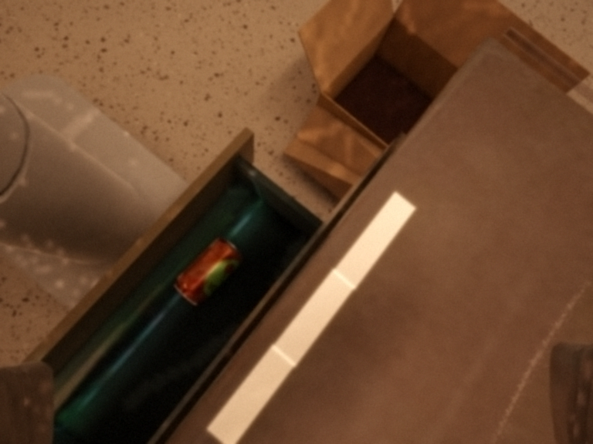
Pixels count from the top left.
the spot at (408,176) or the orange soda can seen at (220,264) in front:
The spot at (408,176).
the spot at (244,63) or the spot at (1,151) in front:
The spot at (1,151).
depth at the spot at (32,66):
1050 mm.
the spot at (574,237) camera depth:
179 mm.
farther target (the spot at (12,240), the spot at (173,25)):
The spot at (173,25).
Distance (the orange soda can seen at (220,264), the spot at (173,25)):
957 mm.
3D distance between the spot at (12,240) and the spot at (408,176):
463 mm.
